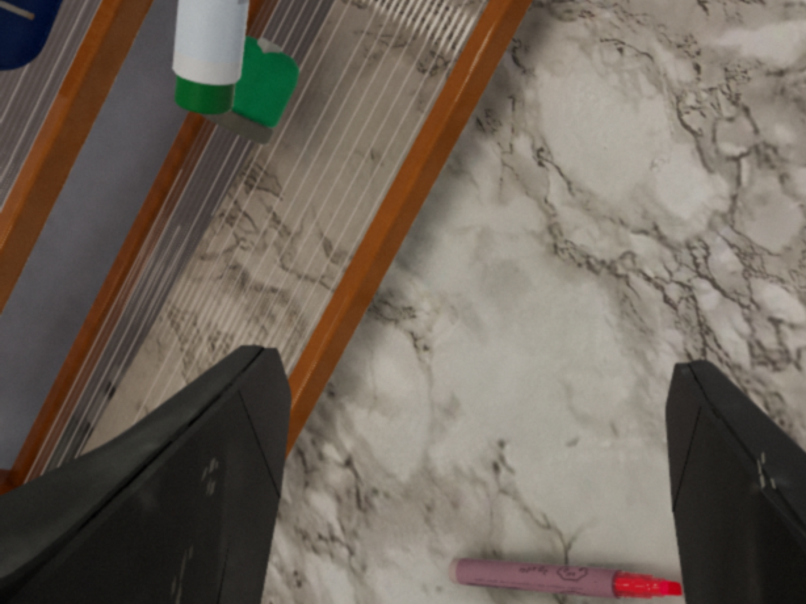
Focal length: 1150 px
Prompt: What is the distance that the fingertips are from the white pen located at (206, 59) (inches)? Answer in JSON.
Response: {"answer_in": 2.6}

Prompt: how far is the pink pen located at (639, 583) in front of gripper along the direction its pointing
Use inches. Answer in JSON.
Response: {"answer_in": 3.4}

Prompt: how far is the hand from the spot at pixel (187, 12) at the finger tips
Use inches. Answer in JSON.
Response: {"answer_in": 2.8}

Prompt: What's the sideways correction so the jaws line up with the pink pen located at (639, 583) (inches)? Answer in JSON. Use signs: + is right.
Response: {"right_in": 2.0}

